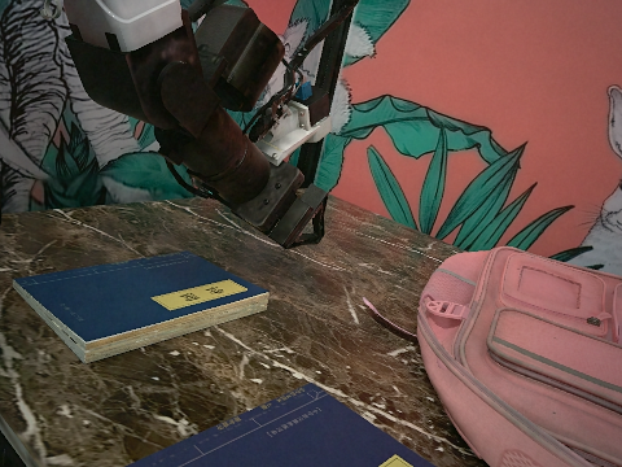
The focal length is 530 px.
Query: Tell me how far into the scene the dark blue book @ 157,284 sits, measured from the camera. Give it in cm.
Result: 48.8cm
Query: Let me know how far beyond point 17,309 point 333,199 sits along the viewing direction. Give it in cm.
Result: 56.2cm
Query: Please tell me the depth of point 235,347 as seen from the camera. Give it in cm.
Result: 44.5cm
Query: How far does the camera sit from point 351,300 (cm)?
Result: 58.6cm
